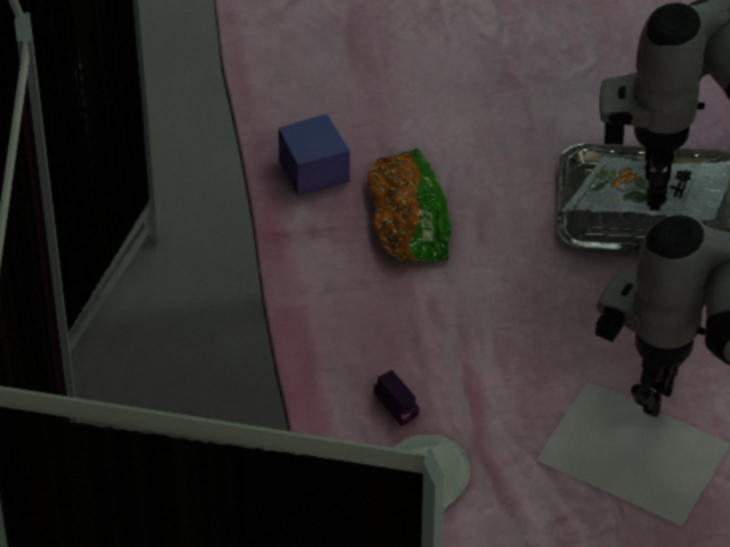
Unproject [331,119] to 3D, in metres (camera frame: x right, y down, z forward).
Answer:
(-0.048, -0.221, 4.485)

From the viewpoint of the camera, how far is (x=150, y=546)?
330.1 centimetres

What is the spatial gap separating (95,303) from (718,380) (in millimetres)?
1312

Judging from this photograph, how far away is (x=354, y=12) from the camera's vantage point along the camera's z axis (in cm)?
461.5

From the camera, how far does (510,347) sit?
4.230 m

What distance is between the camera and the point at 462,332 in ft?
13.928

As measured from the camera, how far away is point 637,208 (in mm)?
4329

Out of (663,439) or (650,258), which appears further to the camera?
(663,439)

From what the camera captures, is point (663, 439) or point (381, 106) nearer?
point (663, 439)

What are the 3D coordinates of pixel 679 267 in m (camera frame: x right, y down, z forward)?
(0.387, -0.007, 3.851)

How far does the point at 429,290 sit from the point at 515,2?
22.02 inches

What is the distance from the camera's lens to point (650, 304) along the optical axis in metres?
3.923

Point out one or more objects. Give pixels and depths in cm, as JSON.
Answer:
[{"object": "purple cube", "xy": [326, 164], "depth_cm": 436.1}, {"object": "white napkin", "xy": [642, 455], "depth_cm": 411.6}]

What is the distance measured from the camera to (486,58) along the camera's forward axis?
14.958 ft

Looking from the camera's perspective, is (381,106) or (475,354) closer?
(475,354)

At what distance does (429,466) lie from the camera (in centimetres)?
308.4

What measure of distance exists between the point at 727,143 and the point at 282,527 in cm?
143.8

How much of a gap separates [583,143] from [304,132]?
0.404m
